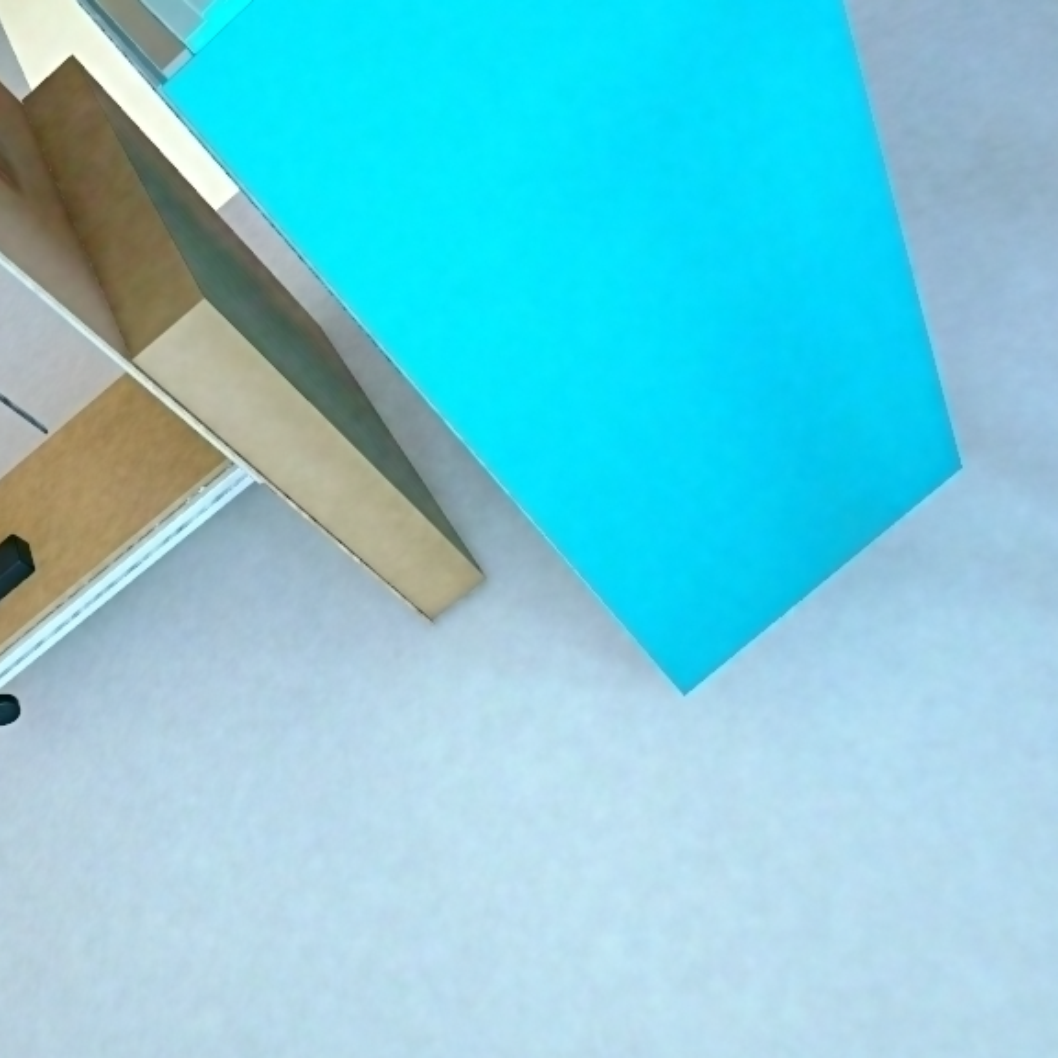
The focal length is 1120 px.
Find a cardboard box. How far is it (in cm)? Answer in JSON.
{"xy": [320, 449], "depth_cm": 118.6}
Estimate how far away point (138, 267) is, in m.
1.100
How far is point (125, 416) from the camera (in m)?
1.797
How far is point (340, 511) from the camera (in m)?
1.258
